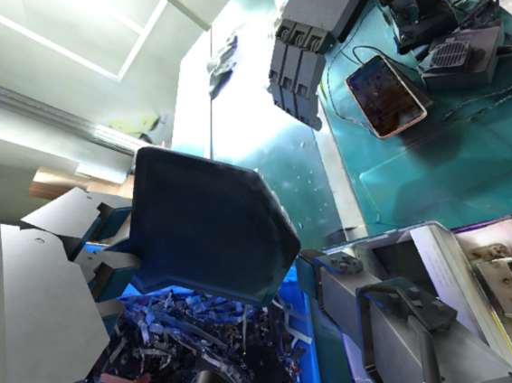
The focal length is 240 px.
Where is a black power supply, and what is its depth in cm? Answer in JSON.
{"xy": [454, 66], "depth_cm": 34.6}
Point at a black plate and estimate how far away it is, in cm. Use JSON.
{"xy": [183, 201], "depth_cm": 15.6}
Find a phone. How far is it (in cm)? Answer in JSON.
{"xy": [371, 79], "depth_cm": 45.5}
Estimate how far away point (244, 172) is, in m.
0.145
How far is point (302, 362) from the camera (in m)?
0.408
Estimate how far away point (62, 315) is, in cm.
6.6
